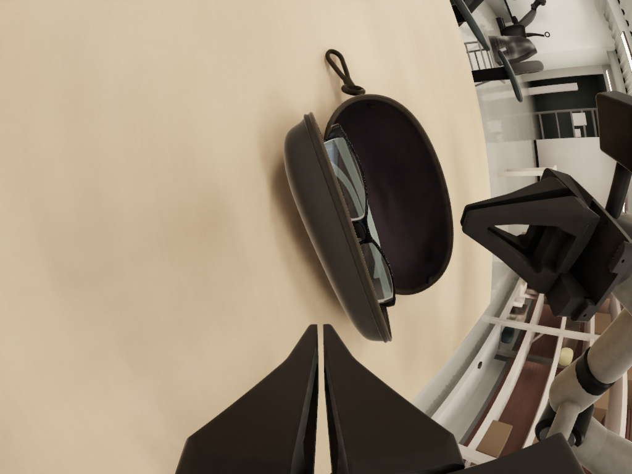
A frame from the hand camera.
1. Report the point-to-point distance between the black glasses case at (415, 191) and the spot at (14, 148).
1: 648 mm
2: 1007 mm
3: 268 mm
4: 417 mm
3
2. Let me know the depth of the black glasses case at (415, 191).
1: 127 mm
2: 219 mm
2
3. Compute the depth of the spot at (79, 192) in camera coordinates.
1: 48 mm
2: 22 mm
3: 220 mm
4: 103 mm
4
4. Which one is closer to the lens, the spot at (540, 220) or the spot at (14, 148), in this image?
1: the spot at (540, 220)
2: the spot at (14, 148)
2
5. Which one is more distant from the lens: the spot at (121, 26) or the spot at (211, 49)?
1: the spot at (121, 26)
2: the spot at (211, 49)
2
